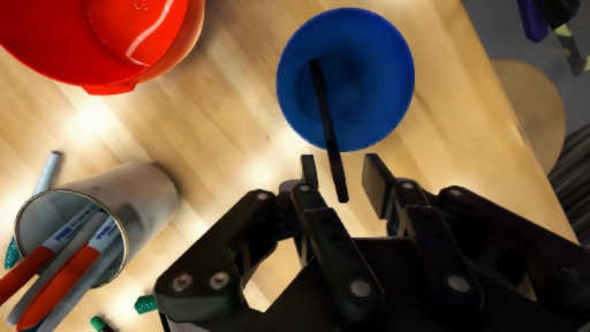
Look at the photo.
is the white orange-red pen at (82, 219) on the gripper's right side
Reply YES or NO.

NO

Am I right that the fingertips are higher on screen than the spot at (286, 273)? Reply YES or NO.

YES

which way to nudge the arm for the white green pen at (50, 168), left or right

left

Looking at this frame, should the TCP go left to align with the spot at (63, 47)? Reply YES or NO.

YES

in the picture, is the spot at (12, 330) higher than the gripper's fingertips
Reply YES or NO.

NO

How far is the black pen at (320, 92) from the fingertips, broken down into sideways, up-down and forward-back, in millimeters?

4 millimetres to the left, 33 millimetres up and 57 millimetres forward

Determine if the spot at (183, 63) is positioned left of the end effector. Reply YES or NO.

YES

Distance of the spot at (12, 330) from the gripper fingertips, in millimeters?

approximately 423 millimetres

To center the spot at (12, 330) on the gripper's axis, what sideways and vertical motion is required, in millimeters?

345 millimetres to the left and 234 millimetres down

